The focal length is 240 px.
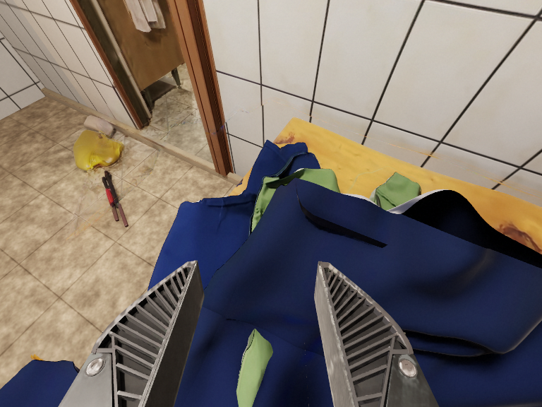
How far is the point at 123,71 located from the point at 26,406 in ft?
5.83

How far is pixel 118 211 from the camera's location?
4.663 ft

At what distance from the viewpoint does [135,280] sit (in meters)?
1.19

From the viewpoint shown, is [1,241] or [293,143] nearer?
[293,143]

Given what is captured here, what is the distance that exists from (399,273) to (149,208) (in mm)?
1498

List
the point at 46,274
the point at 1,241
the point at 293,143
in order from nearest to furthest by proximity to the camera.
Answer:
1. the point at 293,143
2. the point at 46,274
3. the point at 1,241

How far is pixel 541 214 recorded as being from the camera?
441 mm

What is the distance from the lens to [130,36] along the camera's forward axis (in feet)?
4.97

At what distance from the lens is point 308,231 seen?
0.746ft

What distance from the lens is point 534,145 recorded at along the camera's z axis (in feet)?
2.08

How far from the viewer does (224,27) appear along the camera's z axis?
2.719 ft

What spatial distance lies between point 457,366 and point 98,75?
6.584 ft

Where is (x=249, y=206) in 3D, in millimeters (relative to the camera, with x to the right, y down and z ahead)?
(-38, 6, 417)

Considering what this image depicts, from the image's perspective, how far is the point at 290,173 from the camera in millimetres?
492

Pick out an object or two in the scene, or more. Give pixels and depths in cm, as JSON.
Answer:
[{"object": "green cloth", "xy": [248, 383], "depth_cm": 22.6}, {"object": "yellow plastic bag", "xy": [94, 147], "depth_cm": 162.7}, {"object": "pliers", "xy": [111, 197], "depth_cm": 145.2}]

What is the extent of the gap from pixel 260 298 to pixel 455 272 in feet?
0.56

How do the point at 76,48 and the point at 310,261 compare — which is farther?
the point at 76,48

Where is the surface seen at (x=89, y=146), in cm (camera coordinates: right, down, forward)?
(-124.6, -39.0, 163.2)
